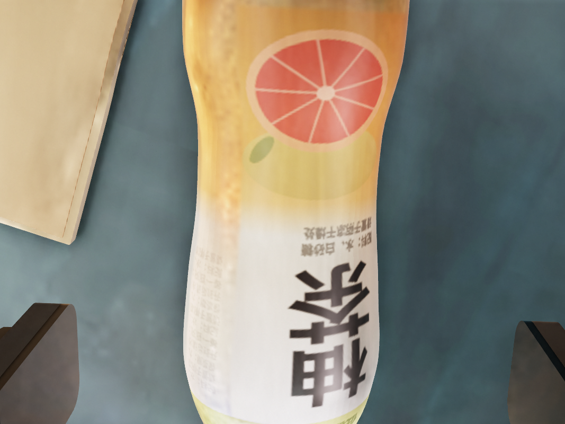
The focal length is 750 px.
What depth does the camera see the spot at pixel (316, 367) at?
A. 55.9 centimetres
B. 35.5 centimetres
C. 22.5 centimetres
C.
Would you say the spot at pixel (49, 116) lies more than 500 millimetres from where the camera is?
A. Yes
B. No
B.
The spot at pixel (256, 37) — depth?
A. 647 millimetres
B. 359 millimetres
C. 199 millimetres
C.
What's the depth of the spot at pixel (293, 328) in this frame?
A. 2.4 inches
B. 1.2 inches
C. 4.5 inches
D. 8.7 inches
D.
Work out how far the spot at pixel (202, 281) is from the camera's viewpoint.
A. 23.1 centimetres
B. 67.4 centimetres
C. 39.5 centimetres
A.
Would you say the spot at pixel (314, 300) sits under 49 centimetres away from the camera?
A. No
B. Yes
B.
